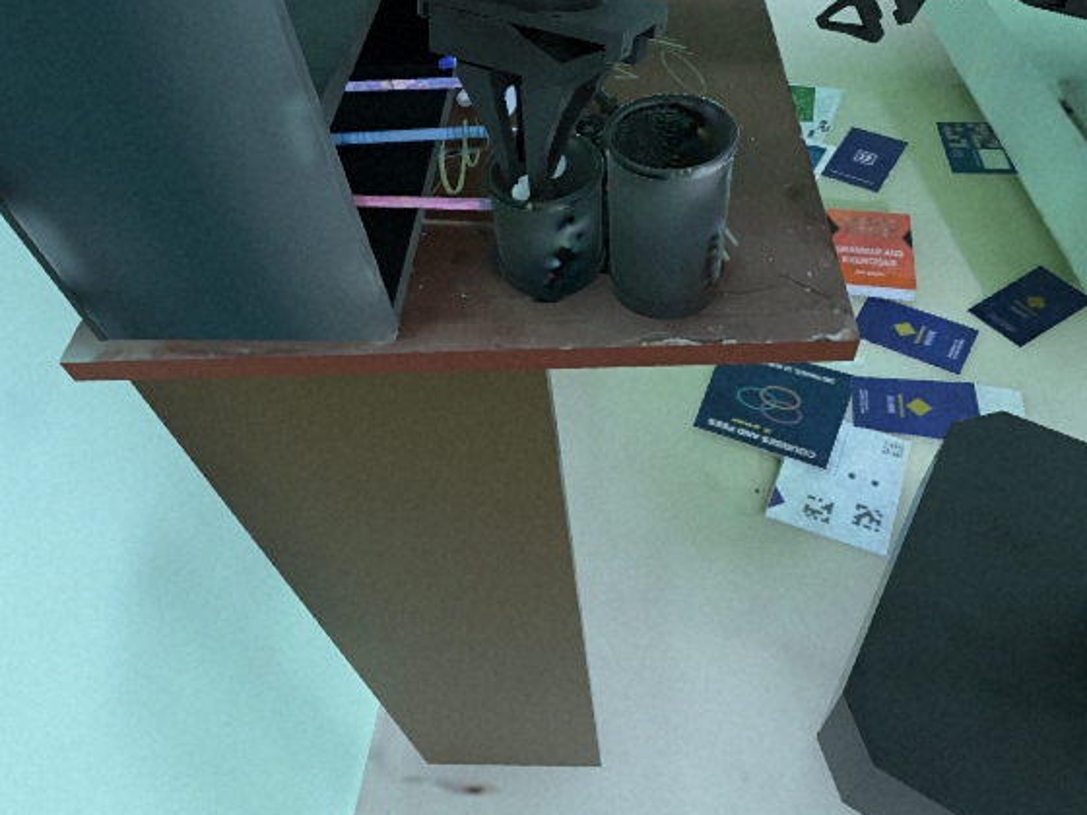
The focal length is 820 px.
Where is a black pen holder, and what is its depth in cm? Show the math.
Position in the image: (639, 237)
Edges: (485, 184), (727, 213)
Size in the image = √((727 − 485)² + (213 − 184)²) = 244 px
Real size ≈ 12.3 cm
Distance = focal length × real size / size in the image = 820 × 12.3 / 244 = 41.3 cm
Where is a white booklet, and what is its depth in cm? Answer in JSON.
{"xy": [876, 474], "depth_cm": 152.4}
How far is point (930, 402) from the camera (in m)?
1.61
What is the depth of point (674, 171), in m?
0.37
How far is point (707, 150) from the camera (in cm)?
41.9
